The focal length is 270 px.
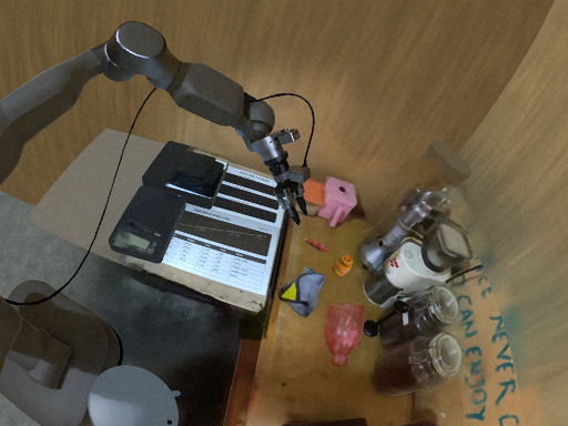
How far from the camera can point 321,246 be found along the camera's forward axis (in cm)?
76.6

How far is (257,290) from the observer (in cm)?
60.6

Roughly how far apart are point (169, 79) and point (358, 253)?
0.697 m

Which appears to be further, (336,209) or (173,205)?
(336,209)

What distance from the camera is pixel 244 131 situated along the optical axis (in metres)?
0.621

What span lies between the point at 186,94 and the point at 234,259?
396 millimetres

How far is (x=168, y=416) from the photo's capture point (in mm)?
581

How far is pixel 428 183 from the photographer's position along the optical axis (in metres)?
0.563

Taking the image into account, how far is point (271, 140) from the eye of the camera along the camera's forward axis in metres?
0.632

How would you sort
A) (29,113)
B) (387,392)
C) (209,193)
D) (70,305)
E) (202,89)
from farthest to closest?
(70,305), (209,193), (387,392), (202,89), (29,113)

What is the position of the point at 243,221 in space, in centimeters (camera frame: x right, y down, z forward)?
(-11.2, 2.3, 72.8)

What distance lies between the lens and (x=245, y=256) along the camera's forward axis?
656 millimetres

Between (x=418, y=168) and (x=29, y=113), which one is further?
(x=418, y=168)

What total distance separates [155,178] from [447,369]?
84.6cm

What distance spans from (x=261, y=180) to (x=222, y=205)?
0.592ft

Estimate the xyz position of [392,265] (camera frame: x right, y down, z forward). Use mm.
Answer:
(263, 128, 600)

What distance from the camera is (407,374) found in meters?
0.457
